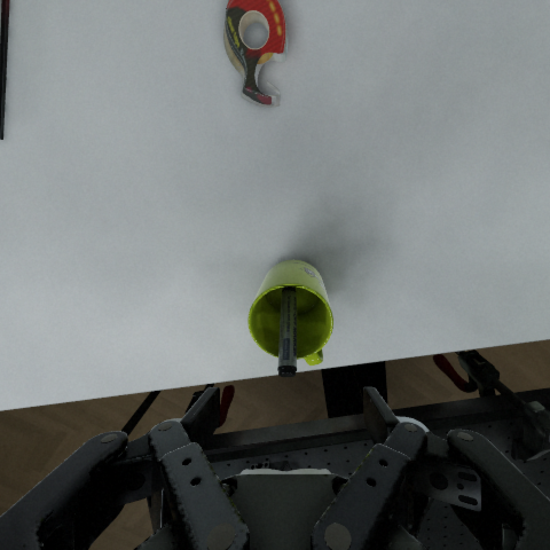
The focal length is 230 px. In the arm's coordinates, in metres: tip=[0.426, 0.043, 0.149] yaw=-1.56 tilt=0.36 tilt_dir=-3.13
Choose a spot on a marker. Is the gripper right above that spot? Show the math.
Marker: at (288, 354)
Where the gripper would land: (295, 315)
Offset right in the picture ≈ -0.006 m
Offset up in the picture ≈ -0.022 m
Picture right, in the arm's axes = (cos(yaw), sin(yaw)) = (cos(-1.56), sin(-1.56)) = (0.011, -1.000)
Picture up, in the arm's axes = (-sin(yaw), cos(yaw)) = (1.000, 0.011)
Move = offset right × picture right + offset up × picture up = -0.006 × (0.011, -1.000) + (-0.022) × (1.000, 0.011) = (-0.022, 0.006) m
Goal = tip + move = (0.426, 0.043) + (-0.022, 0.006) = (0.404, 0.049) m
Length of the move = √((-0.022)² + 0.006²) = 0.023 m
Lined up (within 0.02 m)? 0.023 ≥ 0.02, so no
